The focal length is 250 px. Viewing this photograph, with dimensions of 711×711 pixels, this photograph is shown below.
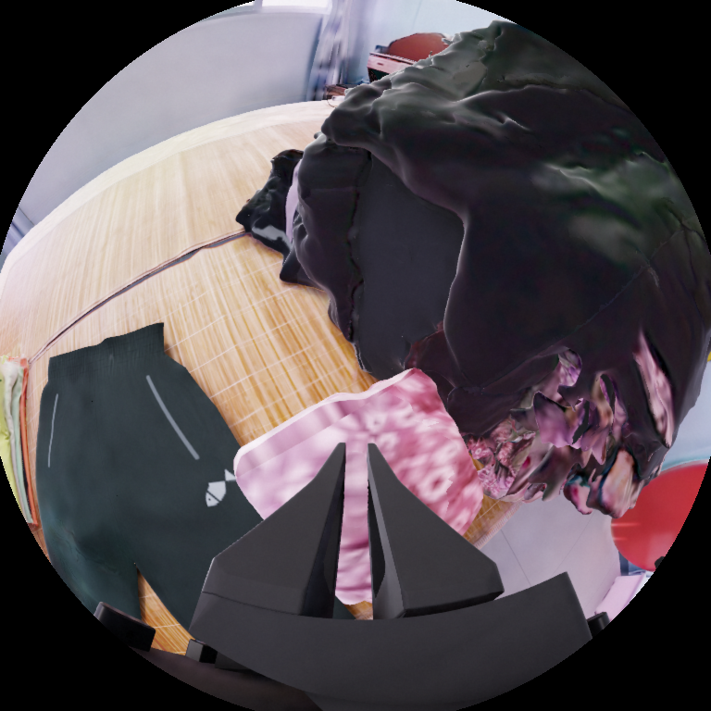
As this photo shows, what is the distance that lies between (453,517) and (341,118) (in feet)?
1.066

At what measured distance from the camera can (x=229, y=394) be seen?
314 millimetres

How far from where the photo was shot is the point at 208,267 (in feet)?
1.230

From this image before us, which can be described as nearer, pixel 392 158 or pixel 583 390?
pixel 583 390

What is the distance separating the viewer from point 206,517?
23.9cm

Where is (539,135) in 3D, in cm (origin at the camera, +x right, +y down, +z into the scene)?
(13.0, -15.6, 9.7)

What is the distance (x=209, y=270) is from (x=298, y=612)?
0.464 meters

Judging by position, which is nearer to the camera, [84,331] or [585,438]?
[585,438]

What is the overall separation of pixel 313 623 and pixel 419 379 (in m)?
0.147

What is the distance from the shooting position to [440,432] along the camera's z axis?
0.136 m

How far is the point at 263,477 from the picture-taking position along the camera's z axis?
0.102 meters

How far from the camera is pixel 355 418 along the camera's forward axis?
126 millimetres

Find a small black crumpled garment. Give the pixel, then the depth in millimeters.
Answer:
(264, 220), 389 millimeters

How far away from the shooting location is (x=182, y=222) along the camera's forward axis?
0.395 m

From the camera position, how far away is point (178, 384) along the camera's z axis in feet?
0.952

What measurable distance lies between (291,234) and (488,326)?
359 mm

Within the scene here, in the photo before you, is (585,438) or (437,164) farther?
(437,164)

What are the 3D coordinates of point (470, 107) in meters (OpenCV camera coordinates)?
(0.094, -0.202, 0.121)
